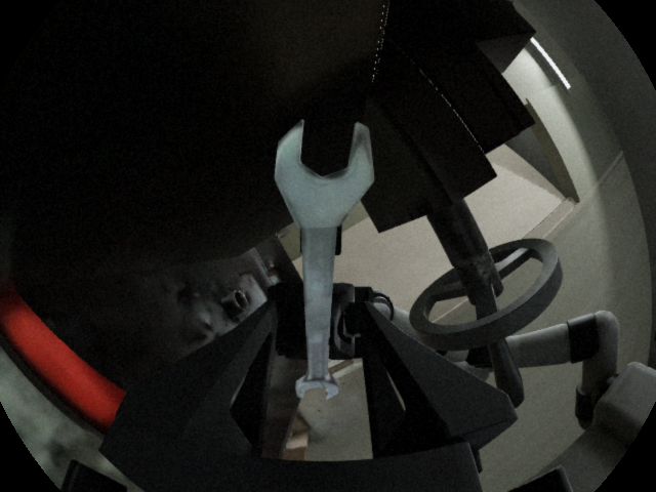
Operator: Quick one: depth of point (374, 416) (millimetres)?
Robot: 77
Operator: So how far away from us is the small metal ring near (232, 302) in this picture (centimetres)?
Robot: 25.6
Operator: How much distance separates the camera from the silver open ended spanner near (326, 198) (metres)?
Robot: 0.105
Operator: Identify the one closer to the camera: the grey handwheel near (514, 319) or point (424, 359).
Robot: point (424, 359)
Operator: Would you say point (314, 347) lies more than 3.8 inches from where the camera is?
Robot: yes
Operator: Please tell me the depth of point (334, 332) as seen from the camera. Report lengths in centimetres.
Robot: 14.2
